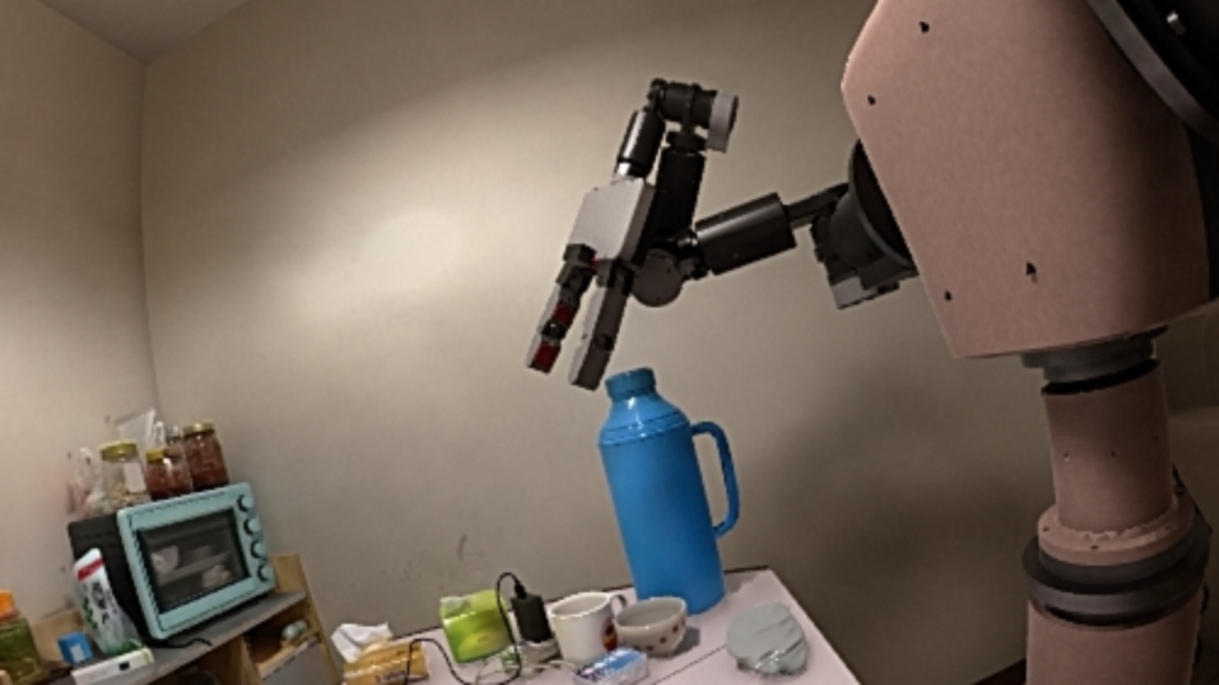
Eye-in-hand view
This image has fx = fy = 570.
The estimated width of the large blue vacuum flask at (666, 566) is one hundred eighty-eight millimetres.
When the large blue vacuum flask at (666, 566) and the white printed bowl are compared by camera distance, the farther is the large blue vacuum flask.
